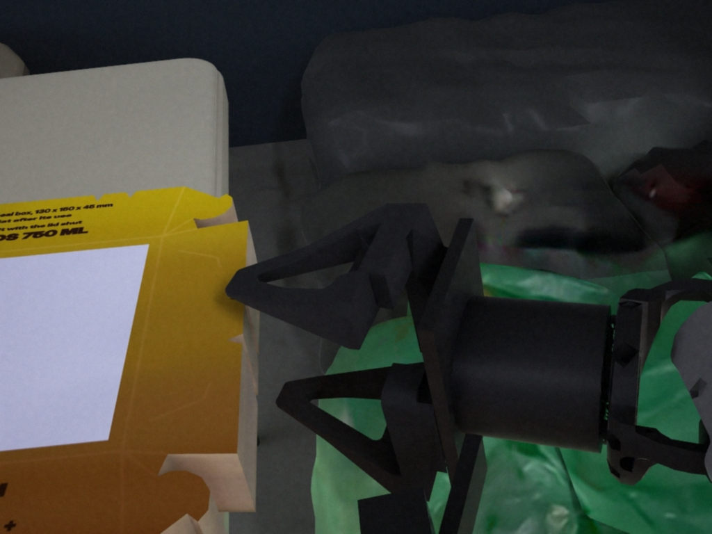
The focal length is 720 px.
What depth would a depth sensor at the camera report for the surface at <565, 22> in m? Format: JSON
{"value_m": 1.76}
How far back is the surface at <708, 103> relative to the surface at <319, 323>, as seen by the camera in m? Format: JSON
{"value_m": 1.28}
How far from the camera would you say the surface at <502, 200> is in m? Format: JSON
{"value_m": 1.41}
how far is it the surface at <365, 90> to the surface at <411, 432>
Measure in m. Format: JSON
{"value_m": 1.35}
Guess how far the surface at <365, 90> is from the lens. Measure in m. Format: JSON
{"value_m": 1.56}
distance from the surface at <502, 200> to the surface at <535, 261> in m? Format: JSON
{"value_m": 0.19}
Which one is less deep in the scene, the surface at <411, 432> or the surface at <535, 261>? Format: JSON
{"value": "surface at <411, 432>"}
